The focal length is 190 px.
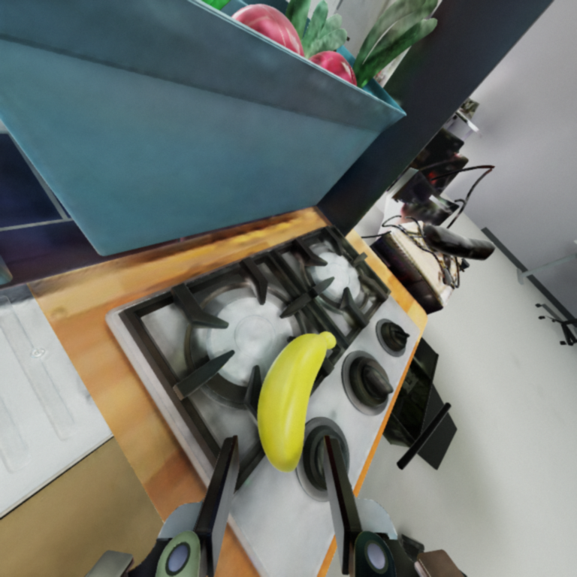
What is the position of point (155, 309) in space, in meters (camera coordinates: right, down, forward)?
(-0.101, 0.016, 0.144)

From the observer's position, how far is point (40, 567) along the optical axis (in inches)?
5.37

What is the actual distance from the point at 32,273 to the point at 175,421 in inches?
5.44

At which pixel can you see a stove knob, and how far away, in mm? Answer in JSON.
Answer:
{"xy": [374, 379], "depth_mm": 183}

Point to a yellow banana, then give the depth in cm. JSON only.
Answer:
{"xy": [285, 390], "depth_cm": 11.2}

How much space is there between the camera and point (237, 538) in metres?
0.118

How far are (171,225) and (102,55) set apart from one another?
0.085 meters

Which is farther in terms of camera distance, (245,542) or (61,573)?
(61,573)

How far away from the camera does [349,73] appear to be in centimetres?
13.7

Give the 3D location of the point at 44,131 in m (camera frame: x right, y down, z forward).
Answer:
(-0.075, -0.049, 0.059)

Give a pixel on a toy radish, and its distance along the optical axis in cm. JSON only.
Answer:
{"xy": [357, 75], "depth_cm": 15.8}

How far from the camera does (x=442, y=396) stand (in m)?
1.089

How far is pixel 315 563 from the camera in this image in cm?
11.9

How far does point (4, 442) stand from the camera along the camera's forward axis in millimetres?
101

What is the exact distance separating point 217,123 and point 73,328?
0.160m

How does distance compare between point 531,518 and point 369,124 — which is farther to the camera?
point 531,518

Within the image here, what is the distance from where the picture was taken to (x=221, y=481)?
8.2cm

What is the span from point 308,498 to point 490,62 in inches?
15.29

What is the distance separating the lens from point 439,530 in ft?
2.410

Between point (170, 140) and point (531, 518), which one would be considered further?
point (531, 518)
